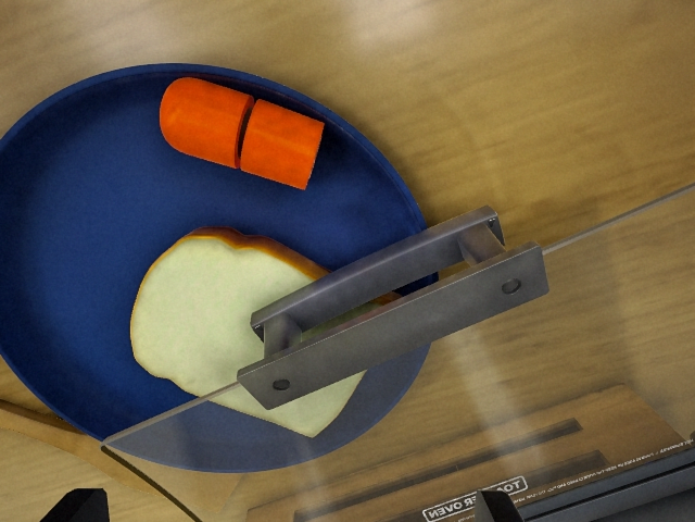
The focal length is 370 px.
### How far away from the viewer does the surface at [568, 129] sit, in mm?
191 millimetres from the camera.

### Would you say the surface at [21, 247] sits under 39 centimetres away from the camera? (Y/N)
Y

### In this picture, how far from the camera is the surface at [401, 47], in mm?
Close to 173 millimetres.

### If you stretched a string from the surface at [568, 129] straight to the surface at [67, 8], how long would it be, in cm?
I get 24.2 centimetres.

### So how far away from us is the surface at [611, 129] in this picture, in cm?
The camera is 19.1 centimetres from the surface at [611, 129].

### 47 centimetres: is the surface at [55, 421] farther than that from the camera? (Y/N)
N

